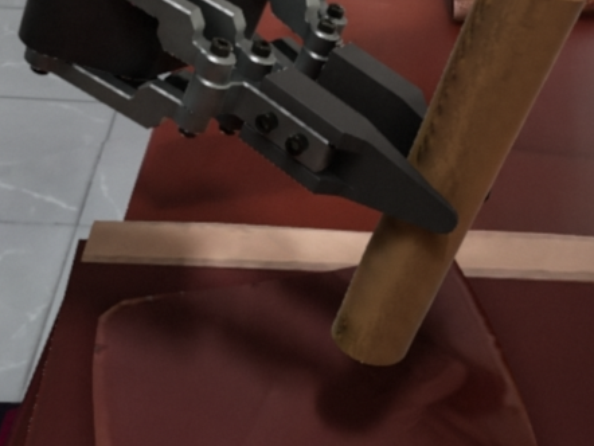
How far is point column 278, row 395 from me, looking through this camera? Use a full sentence.
=> Point column 278, row 395 is at a depth of 0.316m.
Which is more close to camera, point column 136, row 383 or point column 578, row 225? Use a full sentence.
=> Between point column 136, row 383 and point column 578, row 225, the one that comes first in depth is point column 136, row 383.
Give me the range from the camera to point column 93, row 139. Use a full sentence.
=> The camera sees point column 93, row 139 at a depth of 1.660m.
please estimate depth for point column 336, row 247
Use a full sentence.
=> The depth at point column 336, row 247 is 0.377m.
In this picture, how far from the camera is point column 184, row 395? Use a full sentence.
=> Point column 184, row 395 is at a depth of 0.316m.
Can you tell how far point column 101, row 391 is from the camera? Use a full sentence.
=> The depth of point column 101, row 391 is 0.316m.
What's the straight distance from point column 336, row 247 over to point column 184, row 395? Use a full sentence.
=> The distance separating point column 336, row 247 and point column 184, row 395 is roughly 0.093m.
